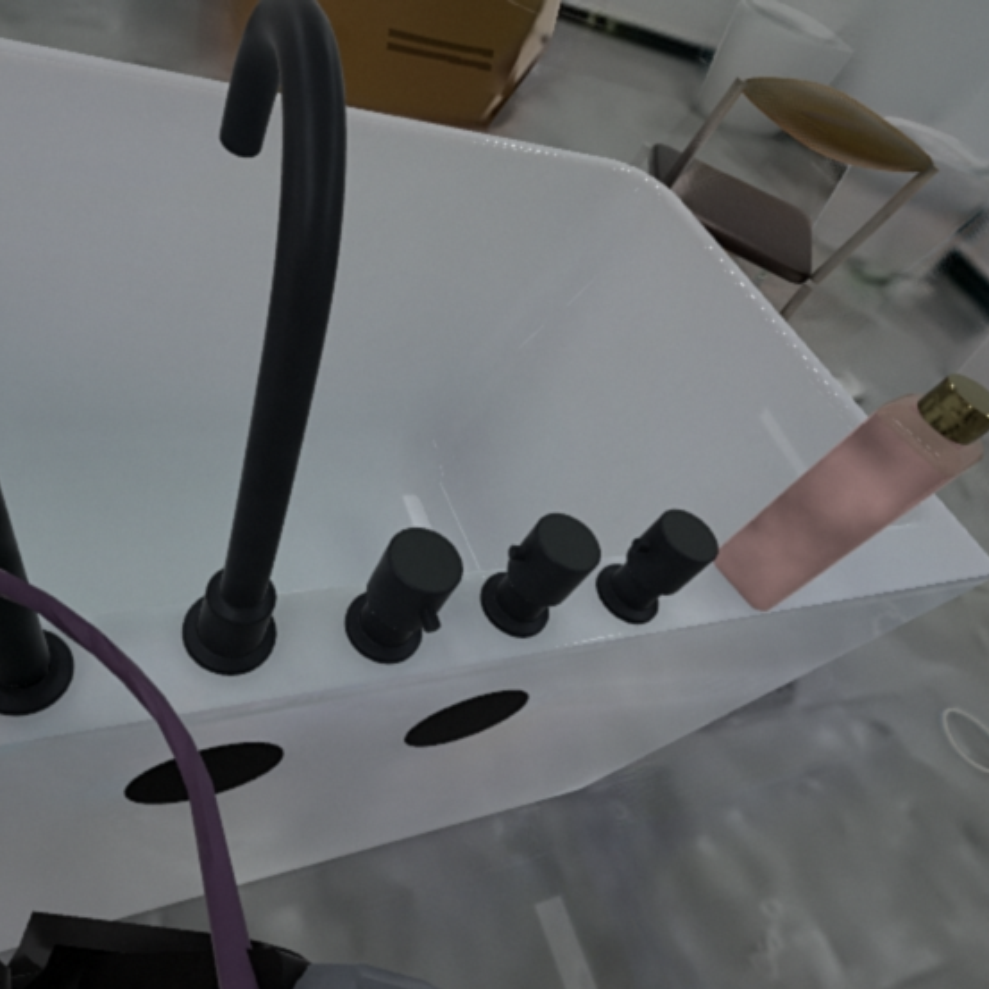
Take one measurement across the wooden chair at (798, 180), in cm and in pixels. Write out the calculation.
Actual size: about 38.9 cm
Endpoints: (718, 100), (861, 243)
Apparent size = sqrt((861 - 718)^2 + (243 - 100)^2) = 202 px
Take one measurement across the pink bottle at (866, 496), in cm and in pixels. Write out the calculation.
Actual size: about 6.2 cm
Endpoints: (832, 448), (887, 525)
Apparent size = sqrt((887 - 832)^2 + (525 - 448)^2) = 95 px
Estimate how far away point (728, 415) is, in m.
0.945
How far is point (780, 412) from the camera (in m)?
0.904
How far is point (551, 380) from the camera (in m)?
1.143
